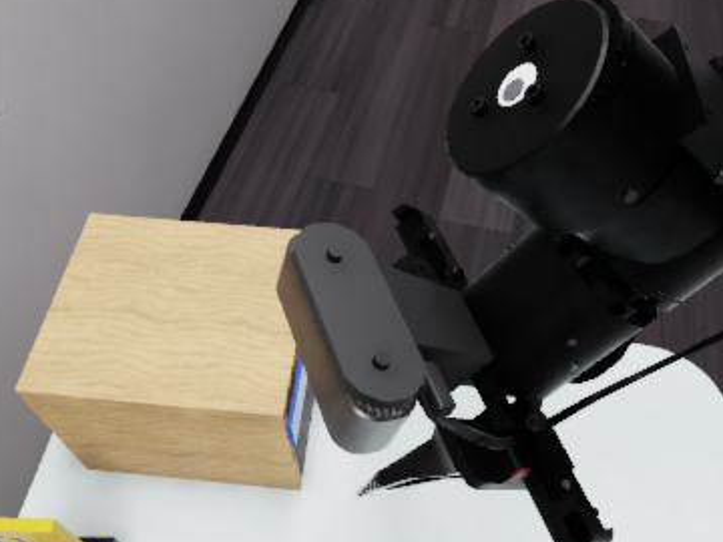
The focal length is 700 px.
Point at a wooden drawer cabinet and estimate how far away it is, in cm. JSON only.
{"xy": [151, 350], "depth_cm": 38.5}
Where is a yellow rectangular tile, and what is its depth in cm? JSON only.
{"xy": [43, 534], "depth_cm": 35.3}
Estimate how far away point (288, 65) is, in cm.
173.3
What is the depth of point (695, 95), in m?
0.203
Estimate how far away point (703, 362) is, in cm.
126.7
